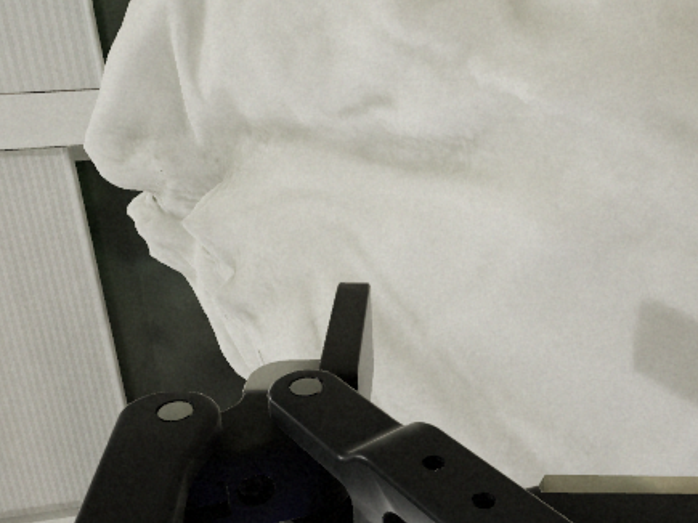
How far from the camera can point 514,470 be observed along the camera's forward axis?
0.242 m

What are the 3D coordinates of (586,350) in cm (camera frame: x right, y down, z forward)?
(6.9, 2.6, 20.7)

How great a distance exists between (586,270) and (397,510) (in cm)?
12.8

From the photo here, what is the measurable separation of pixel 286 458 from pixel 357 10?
0.604ft

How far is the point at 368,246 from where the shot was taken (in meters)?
0.279

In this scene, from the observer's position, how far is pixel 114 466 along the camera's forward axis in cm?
9.8

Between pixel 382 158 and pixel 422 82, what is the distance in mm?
48

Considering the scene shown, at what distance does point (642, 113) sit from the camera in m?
0.179

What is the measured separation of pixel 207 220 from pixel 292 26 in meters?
0.103

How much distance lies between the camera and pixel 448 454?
9.0 centimetres

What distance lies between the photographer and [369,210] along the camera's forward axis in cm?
28.0

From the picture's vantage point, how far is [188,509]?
0.111 meters

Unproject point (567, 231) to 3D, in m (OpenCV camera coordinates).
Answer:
(0.059, -0.008, 0.197)

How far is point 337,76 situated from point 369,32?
27 mm

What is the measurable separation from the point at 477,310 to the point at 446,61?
7.6 cm

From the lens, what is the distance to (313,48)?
0.920 feet

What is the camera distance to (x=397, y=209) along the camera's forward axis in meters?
0.265

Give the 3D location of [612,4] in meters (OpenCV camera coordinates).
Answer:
(0.068, -0.065, 0.193)
